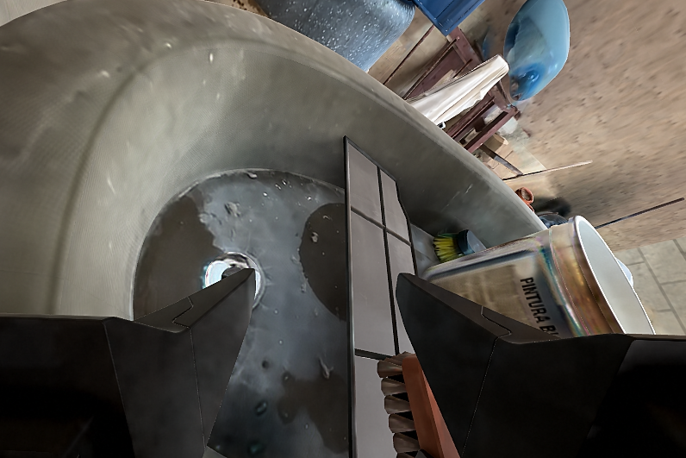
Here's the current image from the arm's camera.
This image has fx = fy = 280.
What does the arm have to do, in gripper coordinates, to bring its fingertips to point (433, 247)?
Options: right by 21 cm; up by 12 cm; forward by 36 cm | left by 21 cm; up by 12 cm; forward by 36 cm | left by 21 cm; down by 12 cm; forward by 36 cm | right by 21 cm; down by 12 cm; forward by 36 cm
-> right by 21 cm; down by 12 cm; forward by 36 cm
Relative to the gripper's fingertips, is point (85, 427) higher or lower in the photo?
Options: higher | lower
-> lower
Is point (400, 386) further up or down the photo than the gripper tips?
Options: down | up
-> down
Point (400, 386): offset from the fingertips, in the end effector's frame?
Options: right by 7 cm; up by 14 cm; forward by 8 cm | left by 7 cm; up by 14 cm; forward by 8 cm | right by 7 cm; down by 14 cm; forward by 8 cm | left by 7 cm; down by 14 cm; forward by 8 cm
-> right by 7 cm; down by 14 cm; forward by 8 cm
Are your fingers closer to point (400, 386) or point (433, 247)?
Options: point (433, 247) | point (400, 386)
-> point (400, 386)
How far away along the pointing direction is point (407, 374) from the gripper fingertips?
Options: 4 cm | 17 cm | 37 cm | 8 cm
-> 8 cm
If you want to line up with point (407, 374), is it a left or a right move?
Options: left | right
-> right
